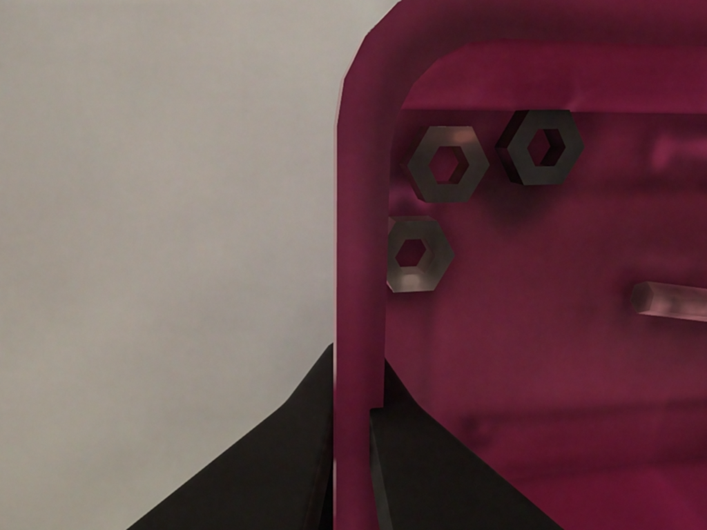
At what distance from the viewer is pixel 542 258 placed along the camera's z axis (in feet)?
0.46

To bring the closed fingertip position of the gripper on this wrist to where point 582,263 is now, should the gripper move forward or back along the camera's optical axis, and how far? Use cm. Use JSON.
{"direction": "forward", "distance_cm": 2.7}

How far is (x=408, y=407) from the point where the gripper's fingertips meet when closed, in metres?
0.04

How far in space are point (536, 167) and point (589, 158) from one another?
0.068 feet

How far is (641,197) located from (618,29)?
8.4 centimetres

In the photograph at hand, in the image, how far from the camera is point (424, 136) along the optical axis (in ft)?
0.39

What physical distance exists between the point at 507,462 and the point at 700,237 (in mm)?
84

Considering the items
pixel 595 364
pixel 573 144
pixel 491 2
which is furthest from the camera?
pixel 595 364

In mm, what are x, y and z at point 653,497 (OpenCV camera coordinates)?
(87, 68, 153)

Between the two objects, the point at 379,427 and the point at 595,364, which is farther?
the point at 595,364

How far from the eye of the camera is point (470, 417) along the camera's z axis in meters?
0.15

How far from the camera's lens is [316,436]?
0.07 metres

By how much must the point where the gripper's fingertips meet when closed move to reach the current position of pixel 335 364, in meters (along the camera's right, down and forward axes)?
(-0.002, -0.008, -0.040)

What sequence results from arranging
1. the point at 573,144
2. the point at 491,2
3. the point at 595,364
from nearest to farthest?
the point at 491,2, the point at 573,144, the point at 595,364

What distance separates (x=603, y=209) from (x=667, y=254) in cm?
2.5

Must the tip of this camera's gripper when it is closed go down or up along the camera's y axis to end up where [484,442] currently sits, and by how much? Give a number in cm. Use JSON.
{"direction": "down", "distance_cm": 2.9}

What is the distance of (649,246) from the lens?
0.477ft

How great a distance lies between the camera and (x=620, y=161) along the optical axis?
13.7 cm

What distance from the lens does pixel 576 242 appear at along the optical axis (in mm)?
141

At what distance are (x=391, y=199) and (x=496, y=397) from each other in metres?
0.07

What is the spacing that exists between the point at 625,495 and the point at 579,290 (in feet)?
0.21

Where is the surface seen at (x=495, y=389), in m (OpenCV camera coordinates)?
(0.040, 0.035, 0.148)

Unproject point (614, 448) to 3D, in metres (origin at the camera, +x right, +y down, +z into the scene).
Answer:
(0.080, 0.056, 0.161)

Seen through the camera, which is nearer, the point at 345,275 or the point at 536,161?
the point at 345,275

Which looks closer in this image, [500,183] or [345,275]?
[345,275]

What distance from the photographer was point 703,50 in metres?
0.07

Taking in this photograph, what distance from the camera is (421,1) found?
0.210 feet
